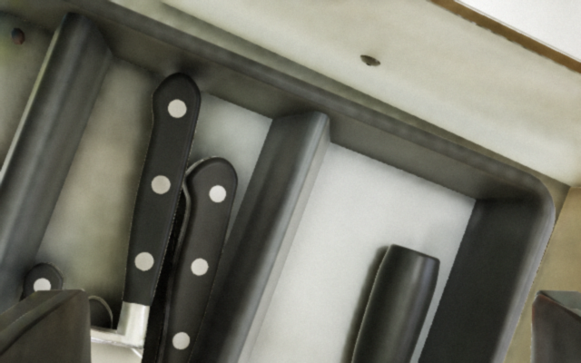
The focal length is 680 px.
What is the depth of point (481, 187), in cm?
32.4
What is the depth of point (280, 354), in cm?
33.1
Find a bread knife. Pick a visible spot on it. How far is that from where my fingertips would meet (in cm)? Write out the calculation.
Where the fingertips would meet: at (309, 334), depth ~ 12.1 cm
Bread knife: at (207, 194), depth ~ 30.4 cm
Ahead = object depth - fingertip depth = 30.4 - 12.1 = 18.3 cm
Right of the fingertips ~ -4.0 cm
Down from the fingertips ~ -2.1 cm
Distance = sqrt(ahead**2 + right**2 + down**2) = sqrt(18.3**2 + (-4.0)**2 + (-2.1)**2) = 18.8 cm
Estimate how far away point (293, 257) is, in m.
0.330
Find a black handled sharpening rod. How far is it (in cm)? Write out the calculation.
Position in the image: (391, 309)
Opposite edges: (368, 301), (424, 320)
Size in pixels = sqrt((424 - 368)**2 + (320 - 301)**2) = 59 px
True size ~ 2.7 cm
Depth = focal length * true size / size in pixels = 680 * 2.7 / 59 = 31.1 cm
